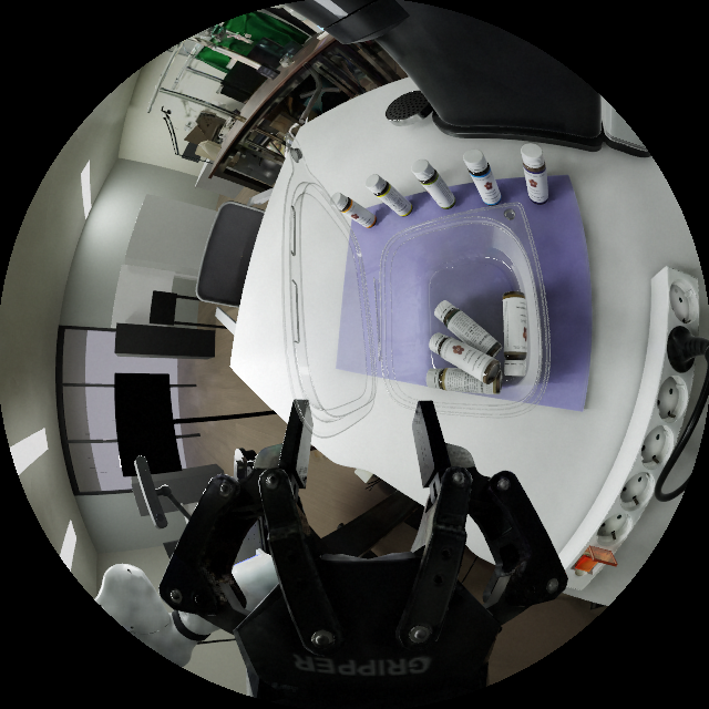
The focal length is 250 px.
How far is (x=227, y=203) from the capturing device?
0.866 metres

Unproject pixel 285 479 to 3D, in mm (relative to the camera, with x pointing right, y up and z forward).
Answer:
(-25, -44, 78)

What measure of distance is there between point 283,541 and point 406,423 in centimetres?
25.2

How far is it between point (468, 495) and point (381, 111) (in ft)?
1.985

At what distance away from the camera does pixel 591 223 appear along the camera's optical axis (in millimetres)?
145

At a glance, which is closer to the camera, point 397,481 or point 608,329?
point 608,329

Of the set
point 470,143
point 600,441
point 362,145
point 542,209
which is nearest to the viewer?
point 600,441

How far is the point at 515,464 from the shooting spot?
201 mm

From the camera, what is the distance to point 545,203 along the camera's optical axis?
0.176m

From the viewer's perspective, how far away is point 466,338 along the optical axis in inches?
8.72

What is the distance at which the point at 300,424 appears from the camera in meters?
0.101

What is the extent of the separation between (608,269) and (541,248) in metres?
0.079

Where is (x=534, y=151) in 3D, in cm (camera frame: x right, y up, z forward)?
(15.5, 17.5, 11.9)

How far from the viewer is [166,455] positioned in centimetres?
72.1

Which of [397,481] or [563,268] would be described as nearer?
[563,268]

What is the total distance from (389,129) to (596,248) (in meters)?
0.395

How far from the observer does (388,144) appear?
318mm
